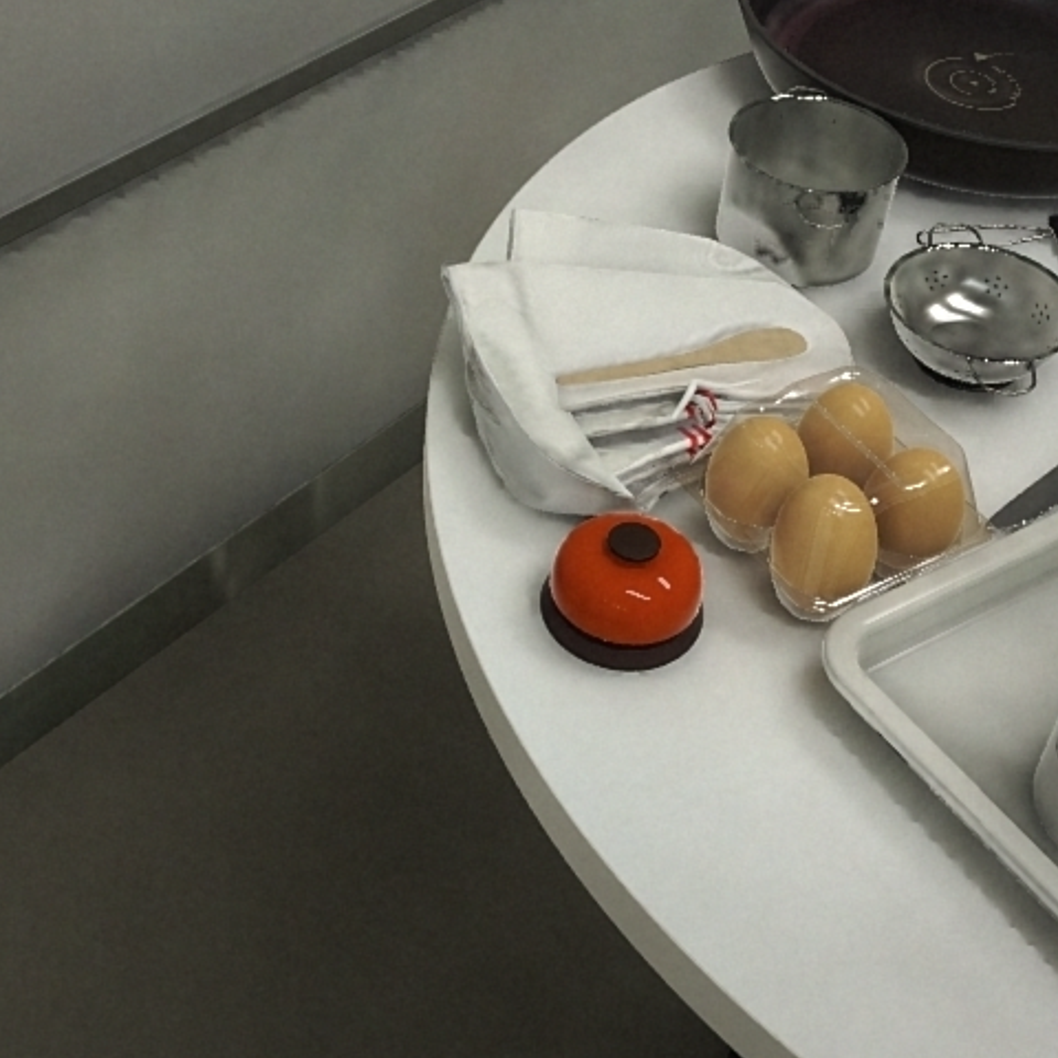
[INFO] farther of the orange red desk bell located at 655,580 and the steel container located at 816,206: the steel container
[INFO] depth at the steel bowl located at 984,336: 38 inches
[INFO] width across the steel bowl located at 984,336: 4 inches
